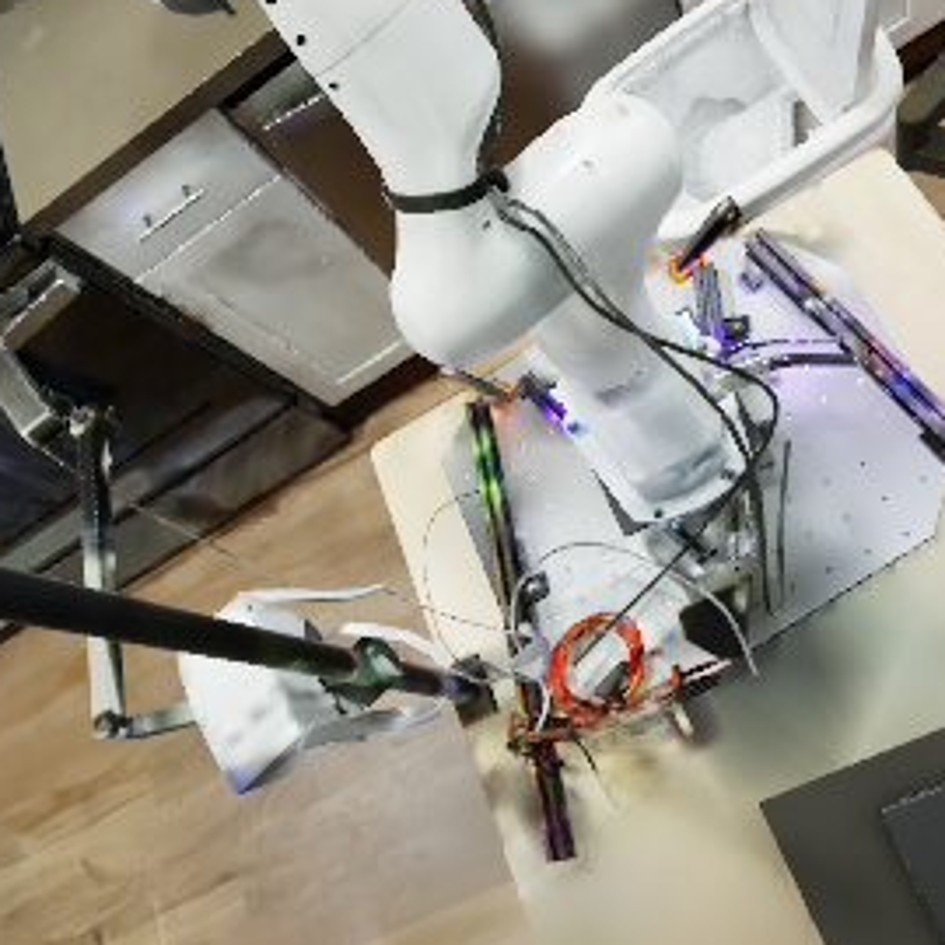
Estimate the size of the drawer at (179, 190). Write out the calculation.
Physical size ≈ 29.4 cm
Edges: (94, 255), (247, 140)
Size in the image = sqrt((247 - 94)^2 + (255 - 140)^2) = 191 px
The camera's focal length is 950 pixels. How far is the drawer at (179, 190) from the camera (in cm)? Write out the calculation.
Depth = focal length * physical size / size in the image = 950 * 29.4 / 191 = 146.2 cm
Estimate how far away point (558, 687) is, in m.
0.996
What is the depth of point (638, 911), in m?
0.946
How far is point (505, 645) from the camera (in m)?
1.073
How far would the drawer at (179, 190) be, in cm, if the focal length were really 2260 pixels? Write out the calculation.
Depth = focal length * physical size / size in the image = 2260 * 29.4 / 191 = 347.9 cm
